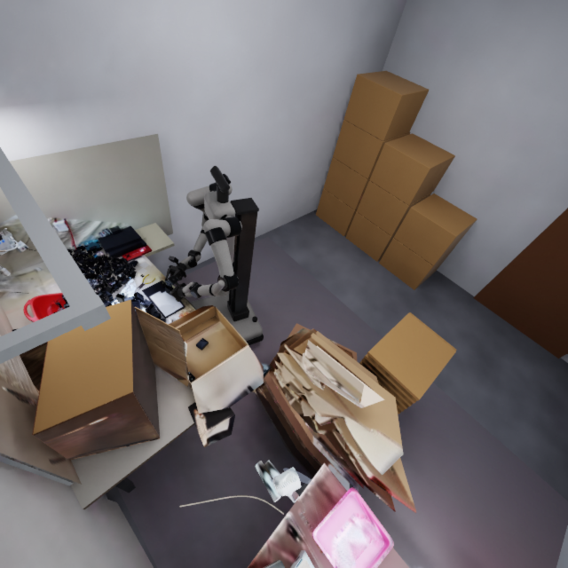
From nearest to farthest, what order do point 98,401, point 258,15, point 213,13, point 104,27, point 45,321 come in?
point 45,321 → point 98,401 → point 104,27 → point 213,13 → point 258,15

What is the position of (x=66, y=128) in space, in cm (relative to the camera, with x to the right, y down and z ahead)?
(-110.5, -79.0, 152.4)

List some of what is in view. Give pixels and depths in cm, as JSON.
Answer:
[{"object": "large cardboard box", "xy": [108, 376], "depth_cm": 93.0}, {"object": "open cardboard box", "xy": [235, 369], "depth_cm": 151.7}, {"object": "black box", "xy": [114, 248], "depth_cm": 191.0}, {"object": "work mat", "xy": [164, 300], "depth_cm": 177.8}, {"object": "pink container", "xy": [344, 535], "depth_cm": 119.1}]

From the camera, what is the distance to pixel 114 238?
194.0 centimetres

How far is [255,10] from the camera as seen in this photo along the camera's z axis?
177.7 centimetres

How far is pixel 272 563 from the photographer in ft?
3.69

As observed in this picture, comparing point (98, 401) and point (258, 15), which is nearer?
point (98, 401)

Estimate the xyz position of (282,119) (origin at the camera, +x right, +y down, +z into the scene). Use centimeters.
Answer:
(-1.1, -135.4, 247.3)

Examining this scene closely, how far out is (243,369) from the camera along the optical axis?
153.2 cm

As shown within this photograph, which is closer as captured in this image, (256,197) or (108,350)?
(108,350)

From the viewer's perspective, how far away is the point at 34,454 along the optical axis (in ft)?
3.02

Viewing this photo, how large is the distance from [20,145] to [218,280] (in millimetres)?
1154

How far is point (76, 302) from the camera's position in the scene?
2.380 feet

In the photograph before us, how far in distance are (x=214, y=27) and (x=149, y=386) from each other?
1.92 meters

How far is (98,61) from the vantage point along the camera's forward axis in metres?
1.44

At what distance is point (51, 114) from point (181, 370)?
54.39 inches

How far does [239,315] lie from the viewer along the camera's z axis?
2300mm

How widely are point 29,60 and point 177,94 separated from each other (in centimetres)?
70.0
